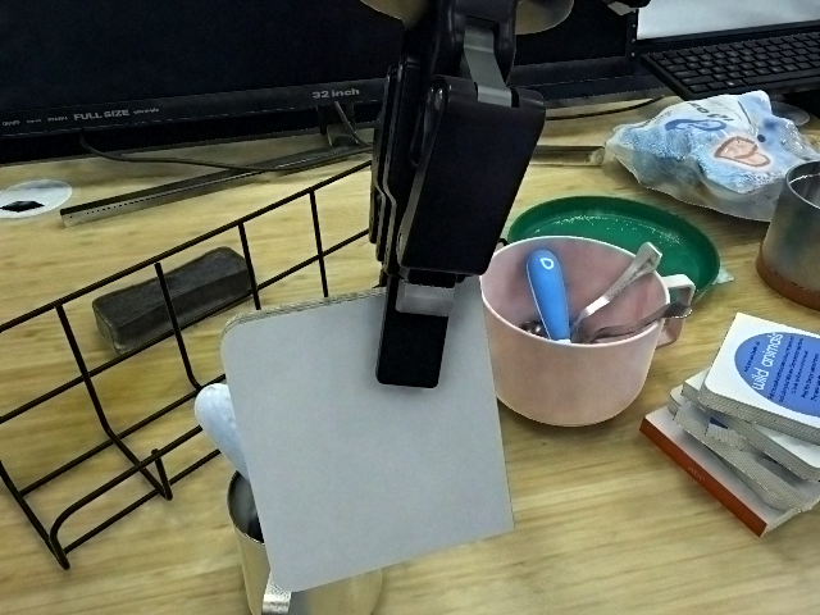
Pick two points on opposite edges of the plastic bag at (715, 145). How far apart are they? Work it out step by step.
Real size ≈ 14.0 cm
Edges: (674, 197), (758, 91)
Size in pixels = √((758 - 674)² + (197 - 91)²) = 135 px
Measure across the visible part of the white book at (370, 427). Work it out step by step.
Real size ≈ 10.3 cm
Edges: (345, 293), (396, 563)
Size in pixels = √((396 - 345)² + (563 - 293)²) = 275 px
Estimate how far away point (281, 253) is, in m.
0.67
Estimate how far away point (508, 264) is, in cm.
51.6
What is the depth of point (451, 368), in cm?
25.0
